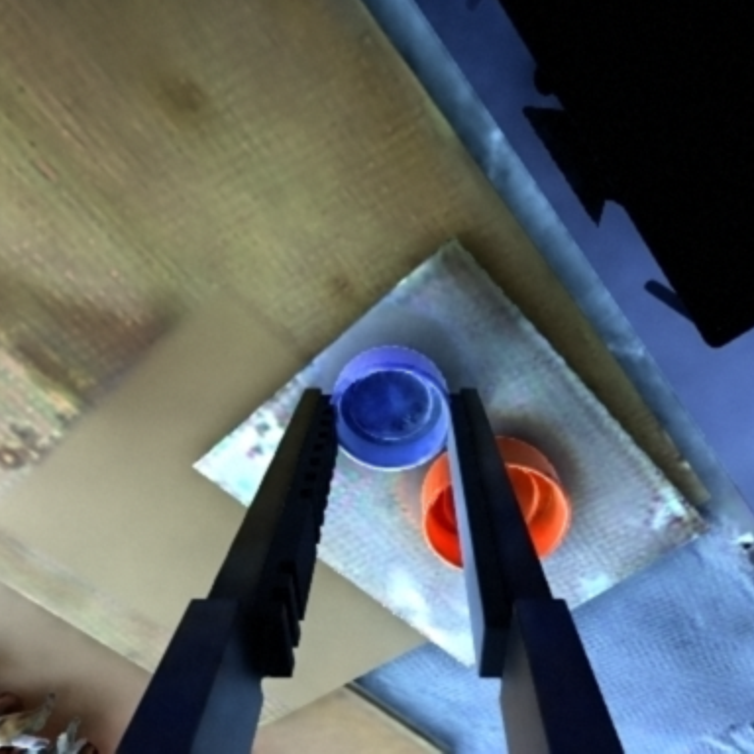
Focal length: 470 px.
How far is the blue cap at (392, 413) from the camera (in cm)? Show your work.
True size ≈ 2.8 cm
Opposite edges: (380, 347), (402, 468)
Size in pixels = √((402 − 380)² + (468 − 347)²) = 123 px
Distance from the camera = focal length × true size / size in pixels = 470 × 2.8 / 123 = 10.7 cm
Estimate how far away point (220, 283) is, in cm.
11.0
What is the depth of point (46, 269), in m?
0.11
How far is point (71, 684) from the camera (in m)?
0.18
